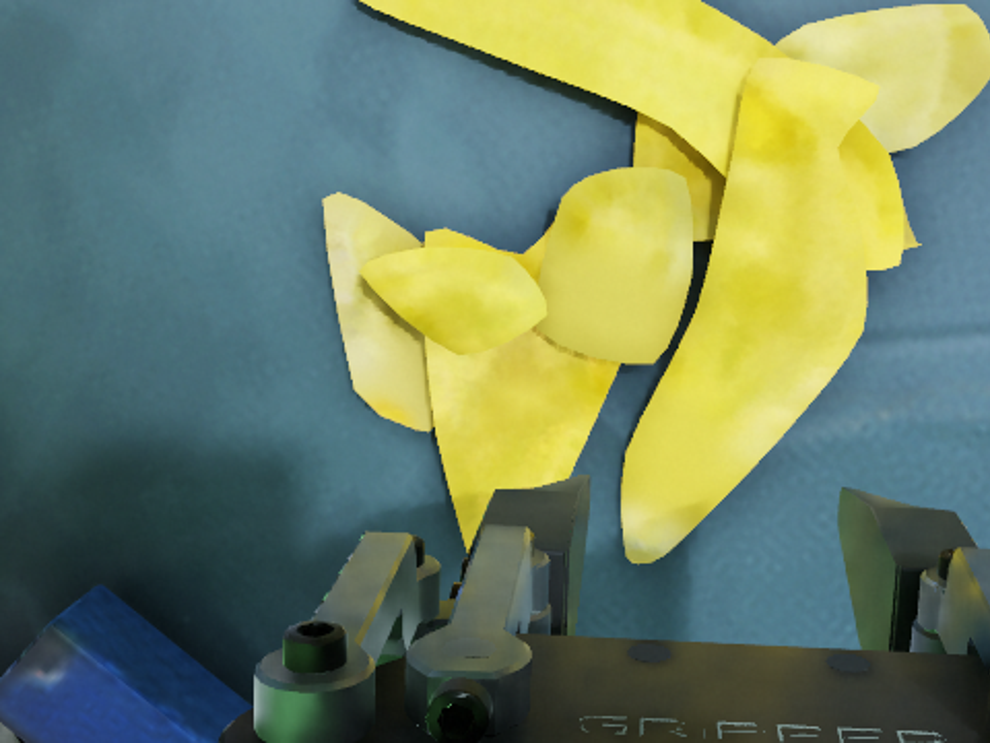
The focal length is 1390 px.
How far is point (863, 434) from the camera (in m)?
0.30
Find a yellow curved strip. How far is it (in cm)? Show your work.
Location: (772, 294)
Edges: (702, 519), (847, 74)
Apparent size = √((847 - 702)² + (519 - 74)²) = 468 px
Physical size ≈ 9.8 cm
Depth = focal length · physical size / apparent size = 1390 · 9.8 / 468 = 29.1 cm
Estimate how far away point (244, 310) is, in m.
0.30
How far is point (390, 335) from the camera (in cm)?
29.5
